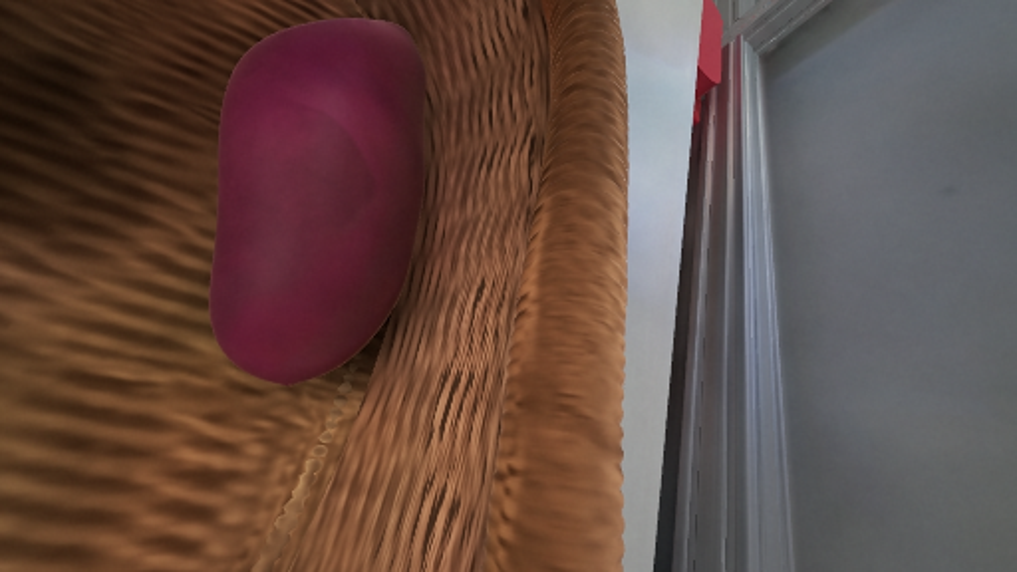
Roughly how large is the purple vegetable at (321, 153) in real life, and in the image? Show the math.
Actual span ≈ 8.3 cm
Endpoints: (308, 380), (330, 20)
Span in pixels = √((330 - 308)² + (380 - 20)²) = 361 px
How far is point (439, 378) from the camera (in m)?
0.080
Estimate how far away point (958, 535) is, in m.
0.206
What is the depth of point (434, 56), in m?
0.122
